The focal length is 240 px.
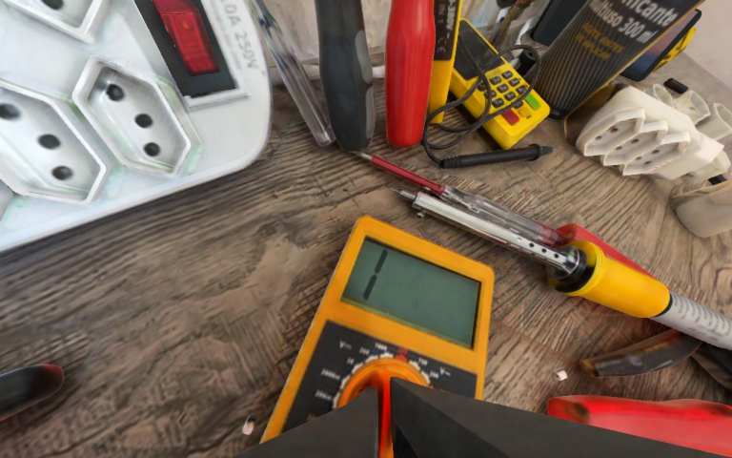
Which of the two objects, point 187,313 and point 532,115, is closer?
point 187,313

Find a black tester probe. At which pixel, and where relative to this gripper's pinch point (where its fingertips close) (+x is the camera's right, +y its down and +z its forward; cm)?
[514, 154], offset (10.1, -11.3, 9.1)

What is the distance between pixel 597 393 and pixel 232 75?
22.9 centimetres

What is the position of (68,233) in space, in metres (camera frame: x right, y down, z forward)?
(-0.122, 0.002, 0.098)

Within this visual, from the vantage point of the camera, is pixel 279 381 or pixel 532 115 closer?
pixel 279 381

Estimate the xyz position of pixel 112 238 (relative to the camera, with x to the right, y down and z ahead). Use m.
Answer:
(-0.107, 0.004, 0.101)

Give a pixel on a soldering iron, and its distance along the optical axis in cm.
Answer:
[582,264], 12.2 cm

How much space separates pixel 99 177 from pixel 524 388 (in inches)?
7.64

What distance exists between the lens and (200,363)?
0.091 m

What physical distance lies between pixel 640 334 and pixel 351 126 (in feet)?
0.703

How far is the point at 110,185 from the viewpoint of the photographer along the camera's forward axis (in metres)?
0.085

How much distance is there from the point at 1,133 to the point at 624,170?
362 mm

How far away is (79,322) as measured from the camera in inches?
3.46

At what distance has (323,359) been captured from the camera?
80 millimetres

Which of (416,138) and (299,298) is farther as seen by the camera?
(416,138)

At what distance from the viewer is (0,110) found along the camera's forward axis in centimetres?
6.8

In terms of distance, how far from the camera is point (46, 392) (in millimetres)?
72

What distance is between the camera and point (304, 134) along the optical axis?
14.6cm

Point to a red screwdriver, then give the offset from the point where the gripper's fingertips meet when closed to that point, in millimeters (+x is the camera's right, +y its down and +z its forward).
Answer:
[405, 50], offset (14, -146, 35)

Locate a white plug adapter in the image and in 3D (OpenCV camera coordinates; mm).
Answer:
[620, 130], at (201, -78, 188)

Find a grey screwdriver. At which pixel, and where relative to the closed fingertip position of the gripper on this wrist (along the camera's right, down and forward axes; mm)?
[352, 95], offset (-12, -123, 34)

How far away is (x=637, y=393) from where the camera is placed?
13.0 cm
